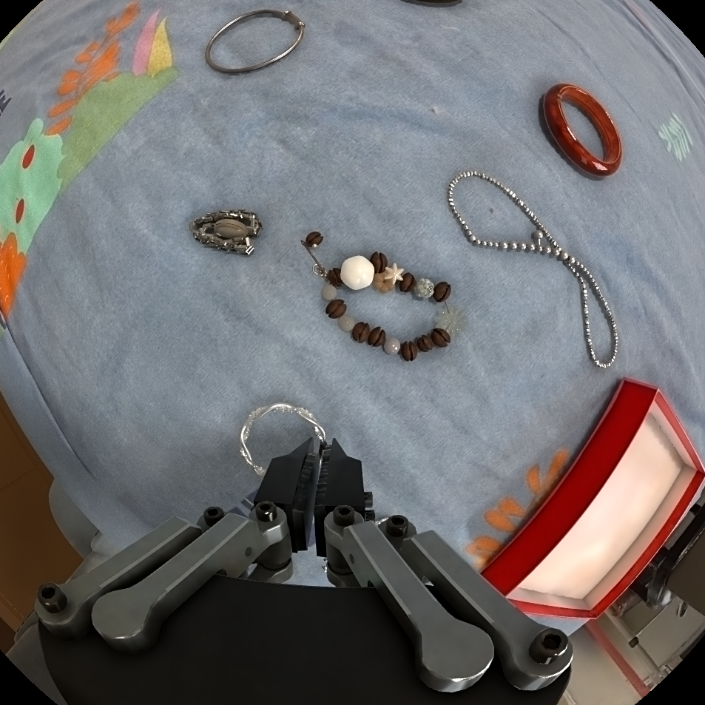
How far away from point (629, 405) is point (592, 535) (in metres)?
0.143

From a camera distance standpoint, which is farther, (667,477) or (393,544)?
(667,477)

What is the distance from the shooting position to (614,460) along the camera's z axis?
15.9 cm

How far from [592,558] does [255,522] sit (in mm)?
358

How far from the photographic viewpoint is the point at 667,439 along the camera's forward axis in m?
0.197

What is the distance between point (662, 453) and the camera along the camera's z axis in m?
0.199

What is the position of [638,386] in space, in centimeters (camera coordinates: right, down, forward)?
(21.3, 2.7, 16.8)

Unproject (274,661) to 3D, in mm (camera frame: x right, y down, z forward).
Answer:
(-12, 48, 31)

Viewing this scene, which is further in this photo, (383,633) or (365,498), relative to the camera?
(365,498)

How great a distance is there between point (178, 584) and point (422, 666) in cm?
4.1

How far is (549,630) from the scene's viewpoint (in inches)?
1.03

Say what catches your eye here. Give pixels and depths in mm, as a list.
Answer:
- thin silver bangle [290, 16]: 128 mm
- silver beaded necklace [501, 243]: 159 mm
- silver metal jewelry [239, 230]: 157 mm
- reddish-brown bangle [567, 92]: 136 mm
- brown beaded bracelet [356, 279]: 155 mm
- silver twisted hoop [317, 426]: 134 mm

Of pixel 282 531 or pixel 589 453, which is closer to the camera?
pixel 282 531

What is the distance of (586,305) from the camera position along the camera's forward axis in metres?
0.169

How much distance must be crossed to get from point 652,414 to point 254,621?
32.3 cm

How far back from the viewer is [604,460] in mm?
168

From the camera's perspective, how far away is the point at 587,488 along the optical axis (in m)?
0.169

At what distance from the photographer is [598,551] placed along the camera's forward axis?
212mm
